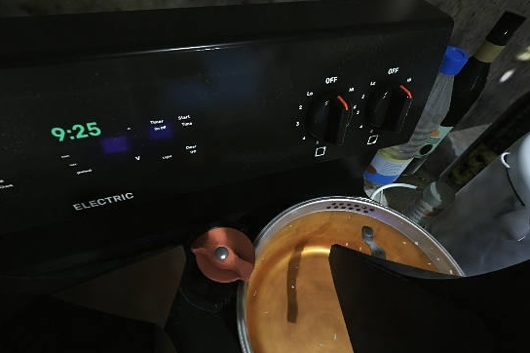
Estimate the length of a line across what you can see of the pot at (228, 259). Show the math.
Physical span ~ 8.5 cm
Edges: (212, 311), (224, 221)
Span in the image = sqrt((224 - 212)**2 + (311 - 221)**2) = 91 px
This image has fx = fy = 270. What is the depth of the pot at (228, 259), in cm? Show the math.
Distance = focal length * physical span / span in the image = 270 * 8.5 / 91 = 25.2 cm
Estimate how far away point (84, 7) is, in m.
0.250
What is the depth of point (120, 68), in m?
0.198
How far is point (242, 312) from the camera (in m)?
0.227
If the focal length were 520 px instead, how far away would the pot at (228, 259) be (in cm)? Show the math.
Distance = focal length * physical span / span in the image = 520 * 8.5 / 91 = 48.6 cm
